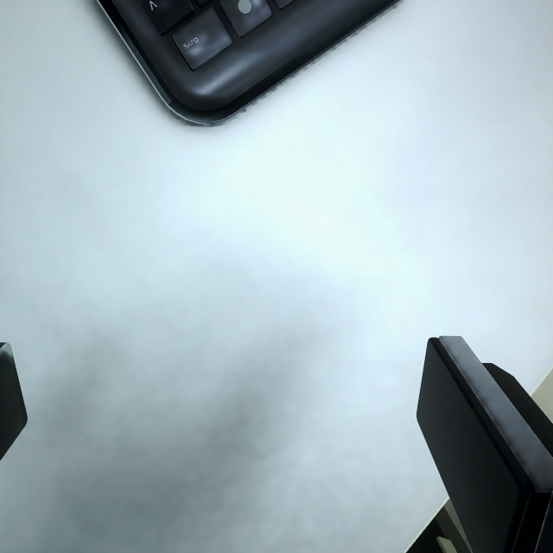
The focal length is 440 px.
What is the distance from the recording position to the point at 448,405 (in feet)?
0.25

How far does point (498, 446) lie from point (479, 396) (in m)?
0.01

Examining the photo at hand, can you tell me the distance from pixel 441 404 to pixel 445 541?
61.9 cm

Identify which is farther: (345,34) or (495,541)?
(345,34)

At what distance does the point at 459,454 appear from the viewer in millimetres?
72

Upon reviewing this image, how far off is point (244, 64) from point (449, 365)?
0.618 ft

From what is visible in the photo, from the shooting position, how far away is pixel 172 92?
216mm

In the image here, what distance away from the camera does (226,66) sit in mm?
215

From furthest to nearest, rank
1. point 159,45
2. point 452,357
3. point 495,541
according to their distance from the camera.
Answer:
point 159,45
point 452,357
point 495,541

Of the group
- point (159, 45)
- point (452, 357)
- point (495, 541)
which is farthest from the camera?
point (159, 45)

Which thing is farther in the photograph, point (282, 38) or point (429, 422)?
point (282, 38)

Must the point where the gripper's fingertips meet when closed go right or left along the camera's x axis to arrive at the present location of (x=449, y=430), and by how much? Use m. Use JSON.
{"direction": "right", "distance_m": 0.041}

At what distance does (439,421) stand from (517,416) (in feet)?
0.06

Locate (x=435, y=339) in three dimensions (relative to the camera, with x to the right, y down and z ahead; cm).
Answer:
(3.1, 1.2, 8.6)

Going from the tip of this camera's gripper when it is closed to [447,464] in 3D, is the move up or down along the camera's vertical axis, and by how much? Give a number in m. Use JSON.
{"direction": "down", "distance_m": 0.017}

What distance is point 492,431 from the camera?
0.205 feet

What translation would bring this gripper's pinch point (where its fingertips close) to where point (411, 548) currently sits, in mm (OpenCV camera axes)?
(236, 436, 626)

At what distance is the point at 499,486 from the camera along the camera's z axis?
0.06 m

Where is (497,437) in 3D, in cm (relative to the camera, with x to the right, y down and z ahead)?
(3.1, 2.3, 6.1)

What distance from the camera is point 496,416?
65 mm

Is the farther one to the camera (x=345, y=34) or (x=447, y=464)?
(x=345, y=34)

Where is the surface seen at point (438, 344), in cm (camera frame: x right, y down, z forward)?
(3.1, 1.3, 8.4)

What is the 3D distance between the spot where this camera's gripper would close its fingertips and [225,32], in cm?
17.0

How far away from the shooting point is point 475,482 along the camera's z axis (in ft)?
0.22

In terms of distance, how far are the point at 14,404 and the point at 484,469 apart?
0.287 ft

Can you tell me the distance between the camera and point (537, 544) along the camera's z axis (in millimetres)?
44
